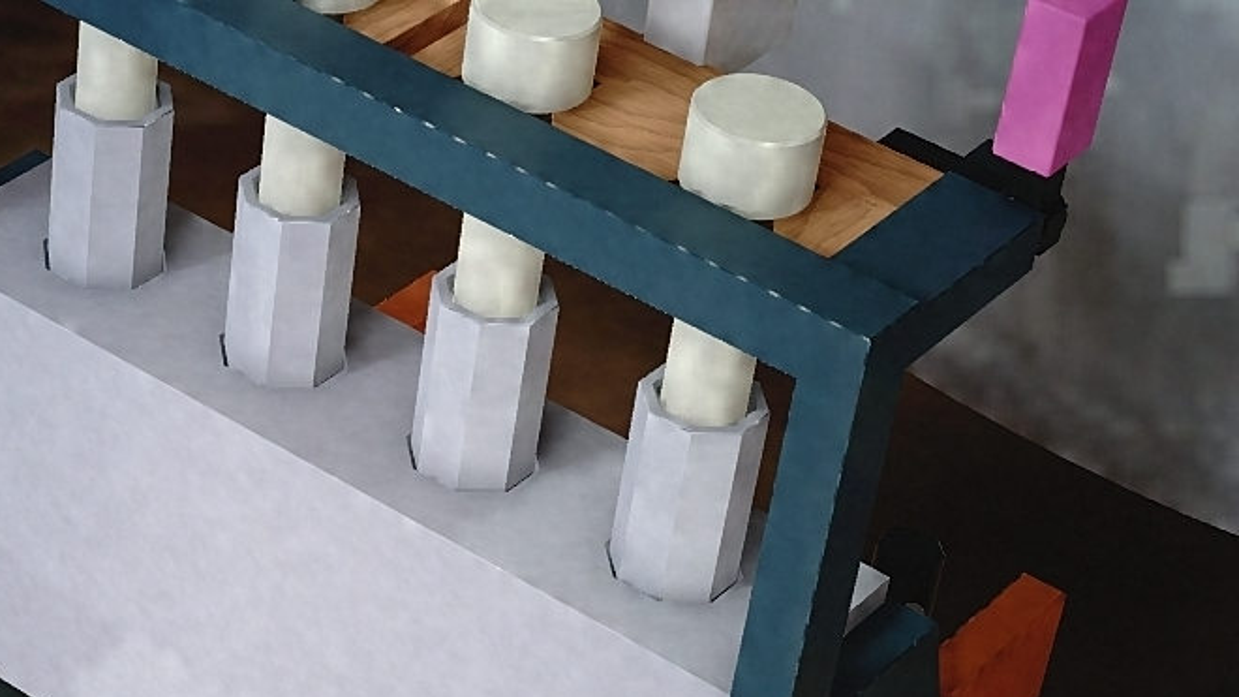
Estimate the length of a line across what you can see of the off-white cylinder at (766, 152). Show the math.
Actual size ≈ 2.4 cm
Edge pixels: (685, 136), (820, 163)
Size in pixels = √((820 - 685)² + (163 - 136)²) = 138 px
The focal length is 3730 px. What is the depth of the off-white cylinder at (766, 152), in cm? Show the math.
Depth = focal length × actual size / size in pixels = 3730 × 2.4 / 138 = 64.9 cm
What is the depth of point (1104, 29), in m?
0.64
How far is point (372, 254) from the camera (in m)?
1.23
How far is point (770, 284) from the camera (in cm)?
62.9
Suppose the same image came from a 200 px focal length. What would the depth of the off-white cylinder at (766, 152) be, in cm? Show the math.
Depth = focal length × actual size / size in pixels = 200 × 2.4 / 138 = 3.5 cm
